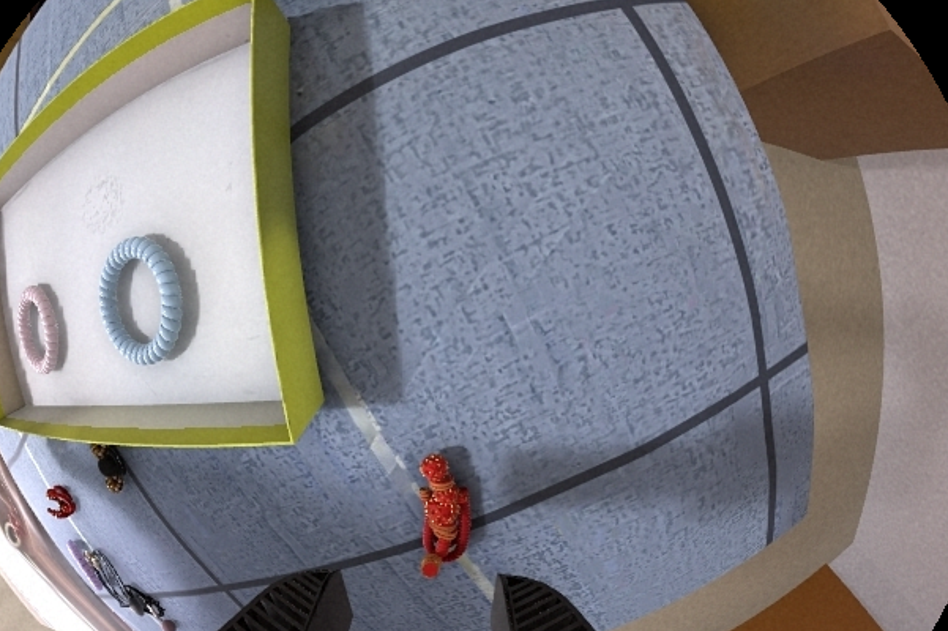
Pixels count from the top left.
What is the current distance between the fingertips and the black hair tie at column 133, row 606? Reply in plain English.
32.8 cm in a straight line.
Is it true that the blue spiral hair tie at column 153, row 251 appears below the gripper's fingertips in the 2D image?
No.
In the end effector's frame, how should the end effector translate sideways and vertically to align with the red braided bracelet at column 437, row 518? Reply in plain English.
It's 0.3 cm right and 1.1 cm down in the gripper's frame.
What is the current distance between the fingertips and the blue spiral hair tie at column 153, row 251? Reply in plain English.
15.3 cm in a straight line.
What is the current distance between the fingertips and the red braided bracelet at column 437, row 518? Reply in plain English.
4.4 cm in a straight line.
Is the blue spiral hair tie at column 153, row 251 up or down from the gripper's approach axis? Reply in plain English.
In the end effector's frame, pointing straight at the blue spiral hair tie at column 153, row 251 requires the gripper to move up.
